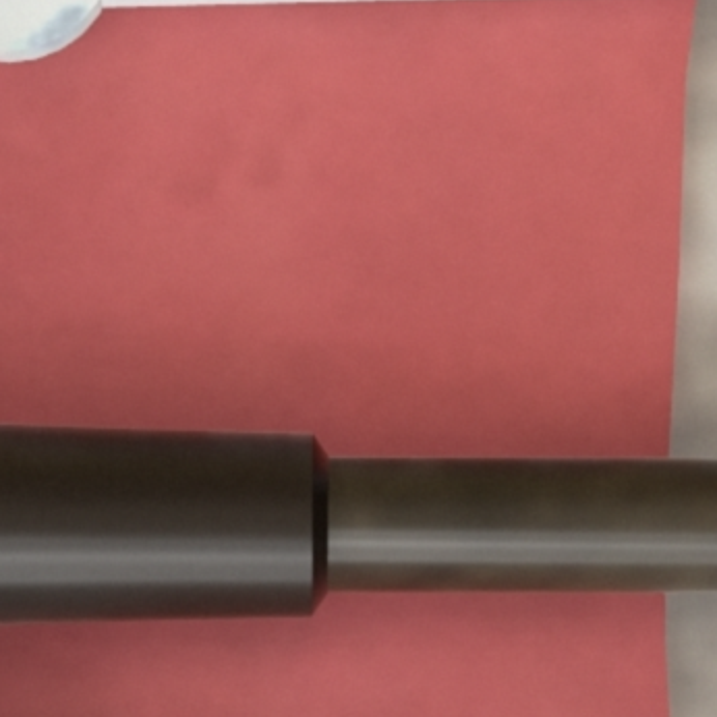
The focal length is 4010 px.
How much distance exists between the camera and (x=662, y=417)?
436 millimetres

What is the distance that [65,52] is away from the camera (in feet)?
1.485

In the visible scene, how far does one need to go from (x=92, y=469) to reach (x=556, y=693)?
56mm

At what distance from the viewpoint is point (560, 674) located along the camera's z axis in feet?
1.395

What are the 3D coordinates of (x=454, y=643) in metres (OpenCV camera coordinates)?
(0.010, 0.030, 0.427)

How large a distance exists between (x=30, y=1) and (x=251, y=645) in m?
0.079

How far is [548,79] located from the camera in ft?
1.477

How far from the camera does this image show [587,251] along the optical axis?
443 millimetres

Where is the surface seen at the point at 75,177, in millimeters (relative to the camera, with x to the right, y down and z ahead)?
(-32, -20, 447)

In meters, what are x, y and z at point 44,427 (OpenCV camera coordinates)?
(-0.033, 0.007, 0.416)

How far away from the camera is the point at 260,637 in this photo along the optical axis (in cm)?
42.7

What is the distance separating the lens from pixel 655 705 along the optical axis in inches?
16.69

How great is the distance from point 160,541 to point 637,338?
0.062m

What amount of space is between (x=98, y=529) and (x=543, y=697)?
0.052 m

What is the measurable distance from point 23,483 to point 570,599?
0.061 meters

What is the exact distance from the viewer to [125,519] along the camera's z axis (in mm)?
409

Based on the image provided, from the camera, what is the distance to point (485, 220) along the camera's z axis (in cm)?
44.4
